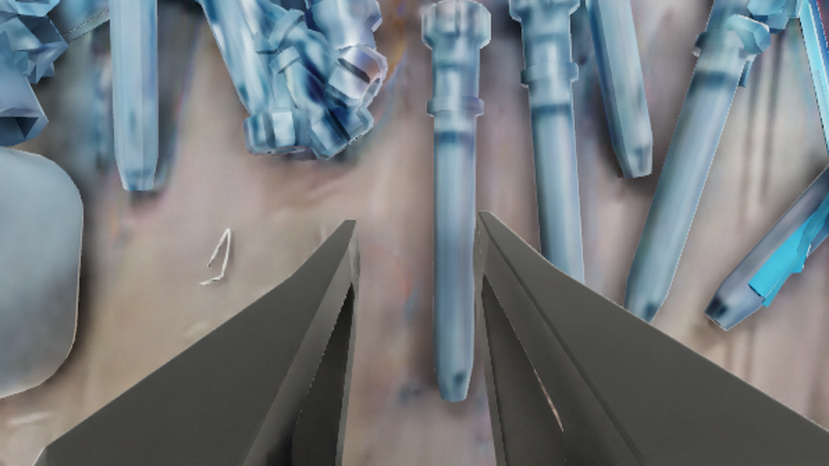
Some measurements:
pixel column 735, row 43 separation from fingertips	4 in.
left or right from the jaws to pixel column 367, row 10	Left.
